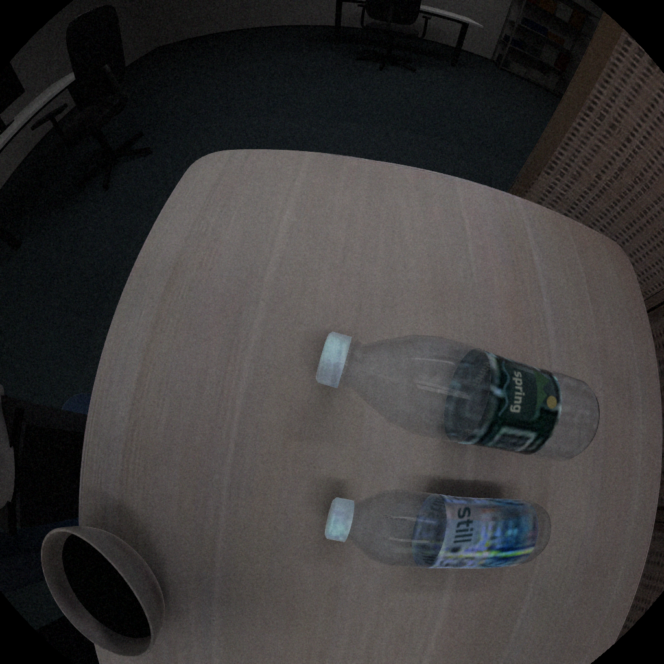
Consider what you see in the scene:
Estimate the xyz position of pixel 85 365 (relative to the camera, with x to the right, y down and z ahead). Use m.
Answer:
(-1.019, 0.138, 0.888)

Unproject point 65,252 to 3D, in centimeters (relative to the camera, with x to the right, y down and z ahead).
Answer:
(-147.3, -43.9, 108.1)

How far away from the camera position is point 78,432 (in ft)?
0.91

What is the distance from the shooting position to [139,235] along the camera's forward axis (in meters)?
1.11

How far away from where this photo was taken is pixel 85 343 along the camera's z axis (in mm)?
919

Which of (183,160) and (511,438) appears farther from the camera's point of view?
(183,160)

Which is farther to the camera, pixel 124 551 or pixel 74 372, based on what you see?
pixel 74 372

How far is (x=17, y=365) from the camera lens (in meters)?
0.85

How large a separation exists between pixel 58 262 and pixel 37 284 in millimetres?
193

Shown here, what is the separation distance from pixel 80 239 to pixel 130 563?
1721 millimetres

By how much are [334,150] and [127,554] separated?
1657mm

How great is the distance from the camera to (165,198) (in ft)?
3.92

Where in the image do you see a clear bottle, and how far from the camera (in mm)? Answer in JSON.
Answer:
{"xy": [423, 526], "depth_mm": 138}

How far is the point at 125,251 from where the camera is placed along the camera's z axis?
1.08 m

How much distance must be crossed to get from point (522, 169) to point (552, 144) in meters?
0.08

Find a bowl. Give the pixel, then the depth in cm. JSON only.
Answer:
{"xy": [98, 560], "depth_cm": 12.2}

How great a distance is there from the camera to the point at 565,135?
0.913 ft

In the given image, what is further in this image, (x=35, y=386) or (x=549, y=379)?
(x=35, y=386)

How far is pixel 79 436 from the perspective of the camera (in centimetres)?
27.7
